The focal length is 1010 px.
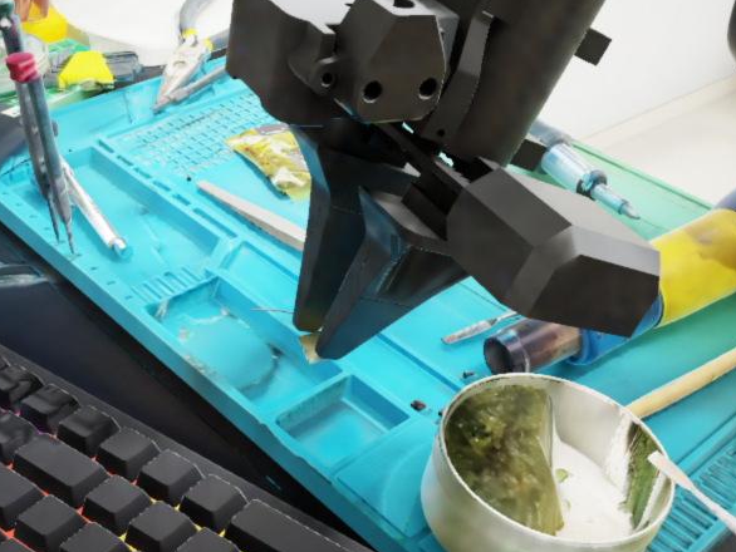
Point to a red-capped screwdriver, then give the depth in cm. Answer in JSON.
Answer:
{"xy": [15, 60], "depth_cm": 41.7}

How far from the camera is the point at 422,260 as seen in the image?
0.351m

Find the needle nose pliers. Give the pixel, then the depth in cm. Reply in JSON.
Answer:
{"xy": [185, 59], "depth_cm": 65.6}

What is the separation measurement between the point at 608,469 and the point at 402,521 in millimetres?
79

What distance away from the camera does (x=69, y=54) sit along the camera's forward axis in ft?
2.192

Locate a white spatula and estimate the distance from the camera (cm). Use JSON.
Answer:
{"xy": [665, 466], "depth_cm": 33.9}

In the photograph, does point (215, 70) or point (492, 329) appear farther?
point (215, 70)

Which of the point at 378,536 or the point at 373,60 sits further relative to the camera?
the point at 378,536

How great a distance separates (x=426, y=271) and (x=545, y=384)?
0.211ft

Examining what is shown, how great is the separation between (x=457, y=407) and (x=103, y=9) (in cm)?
48.6

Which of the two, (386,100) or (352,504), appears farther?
(352,504)

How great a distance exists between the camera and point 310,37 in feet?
0.891

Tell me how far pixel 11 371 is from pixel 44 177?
12.5 cm

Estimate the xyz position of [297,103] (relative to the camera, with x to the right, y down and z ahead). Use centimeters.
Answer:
(-2.0, -4.9, 28.4)

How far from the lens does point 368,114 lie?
0.273 metres

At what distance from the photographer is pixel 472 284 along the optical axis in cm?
48.8

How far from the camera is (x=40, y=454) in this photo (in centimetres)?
33.5

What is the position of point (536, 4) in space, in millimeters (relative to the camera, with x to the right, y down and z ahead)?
(51, -82, 305)

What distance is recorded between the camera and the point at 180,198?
1.777 feet

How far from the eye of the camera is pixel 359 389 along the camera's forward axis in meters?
0.416
